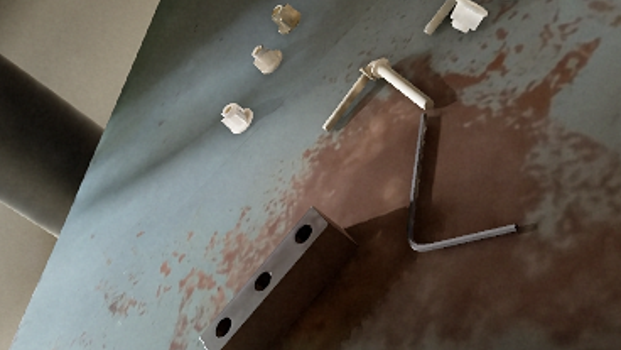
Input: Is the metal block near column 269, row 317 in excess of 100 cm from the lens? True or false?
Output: False.
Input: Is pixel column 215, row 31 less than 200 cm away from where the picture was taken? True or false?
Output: True.
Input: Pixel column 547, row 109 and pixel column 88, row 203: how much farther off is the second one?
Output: About 35.5 cm.
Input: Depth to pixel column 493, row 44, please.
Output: About 72.1 cm.
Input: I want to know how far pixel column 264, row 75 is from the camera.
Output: About 91.0 cm.
